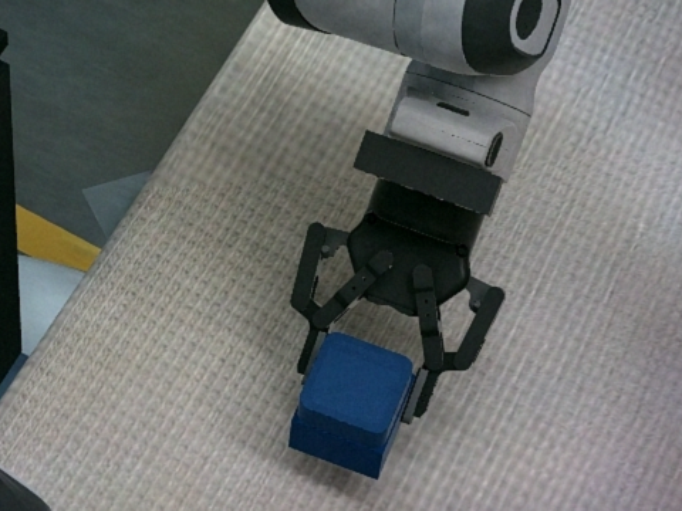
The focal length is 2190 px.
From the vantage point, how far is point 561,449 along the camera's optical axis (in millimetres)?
1493

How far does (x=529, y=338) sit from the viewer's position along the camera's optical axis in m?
1.537

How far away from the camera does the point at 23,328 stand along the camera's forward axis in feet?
7.119

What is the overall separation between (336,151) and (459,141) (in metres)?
0.257

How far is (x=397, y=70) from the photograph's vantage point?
164.5 centimetres

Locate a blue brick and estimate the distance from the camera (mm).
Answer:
(354, 381), 1398 mm

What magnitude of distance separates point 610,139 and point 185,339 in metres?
0.363

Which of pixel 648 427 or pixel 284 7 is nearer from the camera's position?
pixel 284 7

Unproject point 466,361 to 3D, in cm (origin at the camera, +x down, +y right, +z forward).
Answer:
(6.9, 8.2, 142.5)

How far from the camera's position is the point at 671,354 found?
1541 millimetres

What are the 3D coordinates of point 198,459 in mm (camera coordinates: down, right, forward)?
(136, -95, 1457)

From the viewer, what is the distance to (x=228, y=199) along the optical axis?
1.566 m

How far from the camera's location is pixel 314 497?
1.454 meters

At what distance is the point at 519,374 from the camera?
1520 mm

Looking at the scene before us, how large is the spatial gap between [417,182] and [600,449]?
25.4 centimetres

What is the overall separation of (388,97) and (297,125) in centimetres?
7.4

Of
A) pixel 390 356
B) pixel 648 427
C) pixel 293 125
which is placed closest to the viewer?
pixel 390 356

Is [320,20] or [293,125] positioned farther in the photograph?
[293,125]
